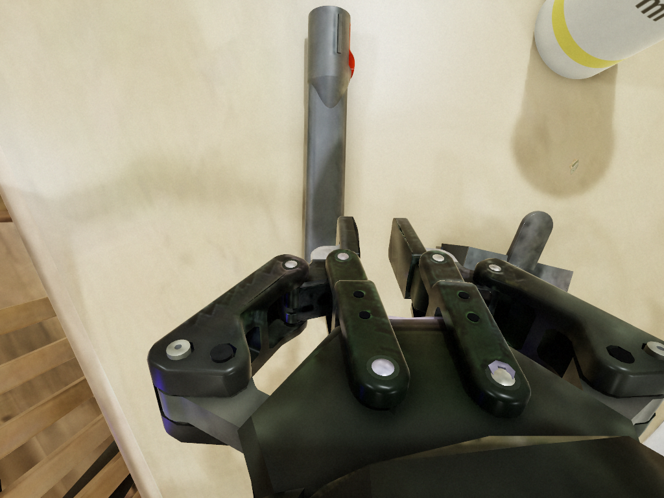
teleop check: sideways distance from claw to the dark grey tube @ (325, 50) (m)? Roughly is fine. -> left by 0.02 meters
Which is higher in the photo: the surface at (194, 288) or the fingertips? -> the fingertips
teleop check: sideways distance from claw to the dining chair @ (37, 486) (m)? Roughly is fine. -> left by 0.26 meters
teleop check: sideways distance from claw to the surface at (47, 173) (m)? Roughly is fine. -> left by 0.25 meters
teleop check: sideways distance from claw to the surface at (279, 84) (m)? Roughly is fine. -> left by 0.06 meters
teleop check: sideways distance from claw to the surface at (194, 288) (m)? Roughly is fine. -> left by 0.13 meters
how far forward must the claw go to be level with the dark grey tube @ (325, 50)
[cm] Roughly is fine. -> 16 centimeters
